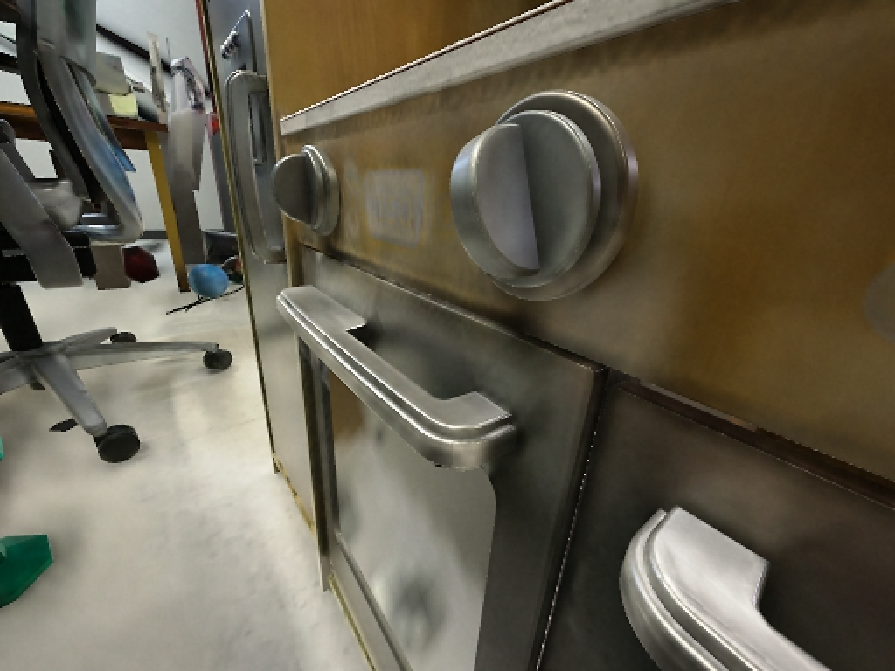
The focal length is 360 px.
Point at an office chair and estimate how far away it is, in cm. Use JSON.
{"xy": [46, 34], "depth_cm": 55.6}
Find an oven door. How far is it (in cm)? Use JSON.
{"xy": [441, 456], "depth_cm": 12.9}
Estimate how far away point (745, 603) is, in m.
0.07
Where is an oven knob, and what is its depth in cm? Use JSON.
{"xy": [511, 235], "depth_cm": 9.7}
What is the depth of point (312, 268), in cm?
31.2
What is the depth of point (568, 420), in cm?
11.7
